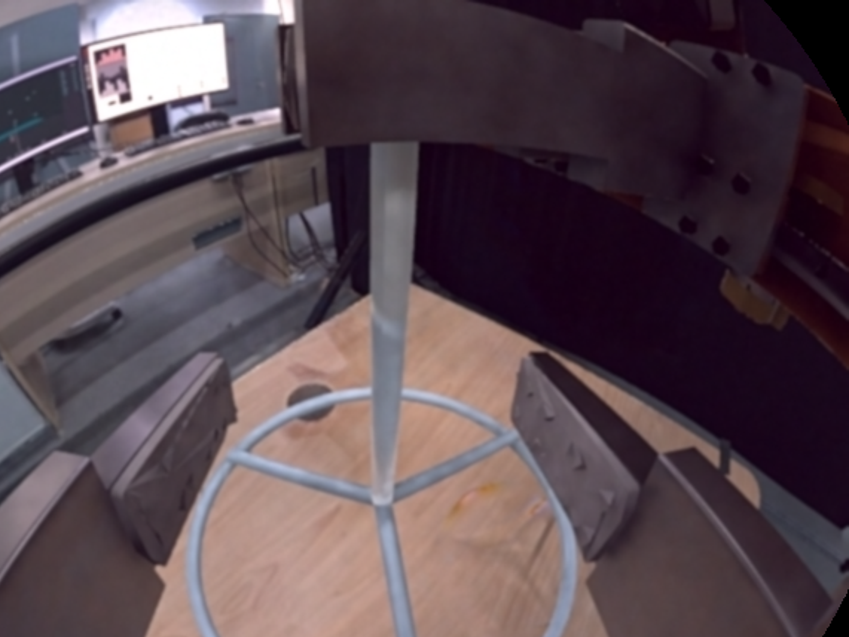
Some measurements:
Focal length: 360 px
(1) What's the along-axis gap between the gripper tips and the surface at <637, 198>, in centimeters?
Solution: 1.5 cm
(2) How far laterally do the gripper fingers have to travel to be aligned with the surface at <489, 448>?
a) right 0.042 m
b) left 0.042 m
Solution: a
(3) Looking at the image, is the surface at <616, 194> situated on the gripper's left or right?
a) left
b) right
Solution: b
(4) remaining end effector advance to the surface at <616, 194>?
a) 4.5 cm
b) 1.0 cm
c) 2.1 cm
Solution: c
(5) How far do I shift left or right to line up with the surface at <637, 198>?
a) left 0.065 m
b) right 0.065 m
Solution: b
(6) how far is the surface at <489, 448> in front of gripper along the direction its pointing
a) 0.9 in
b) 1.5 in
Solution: b
